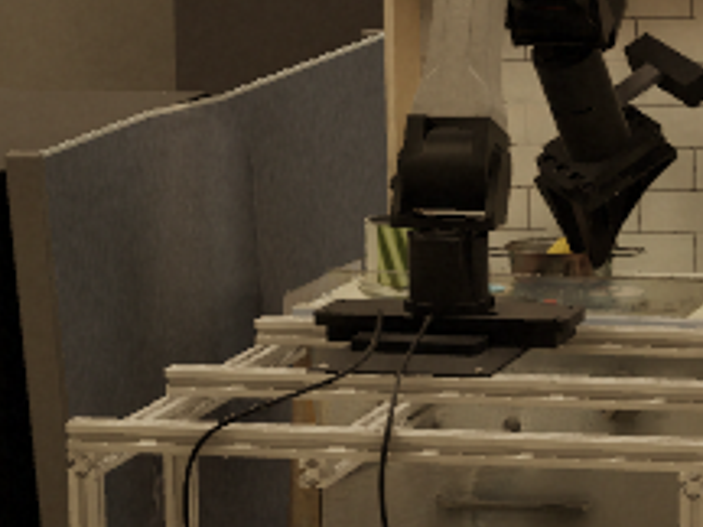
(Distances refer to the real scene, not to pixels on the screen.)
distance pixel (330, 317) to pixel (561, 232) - 0.6 m
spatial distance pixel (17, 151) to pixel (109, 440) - 0.7 m
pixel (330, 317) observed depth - 3.6 m
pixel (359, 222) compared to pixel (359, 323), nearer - pixel (359, 323)
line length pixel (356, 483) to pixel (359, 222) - 0.8 m
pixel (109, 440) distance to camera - 3.3 m
